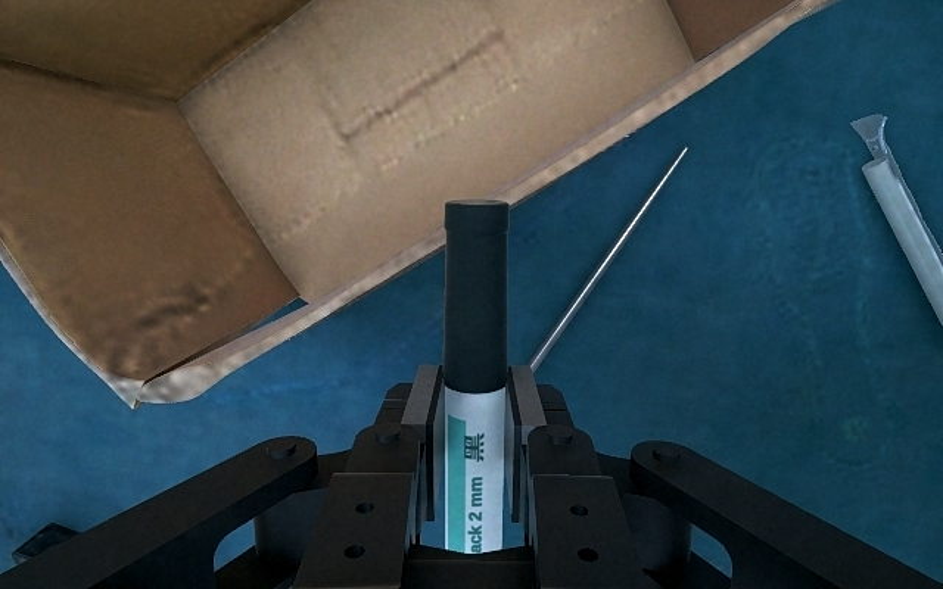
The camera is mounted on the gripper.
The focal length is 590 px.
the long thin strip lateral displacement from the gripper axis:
0.186 m to the right
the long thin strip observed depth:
0.269 m
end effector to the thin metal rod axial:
0.151 m
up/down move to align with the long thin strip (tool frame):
0.054 m up
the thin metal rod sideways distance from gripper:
0.066 m to the right
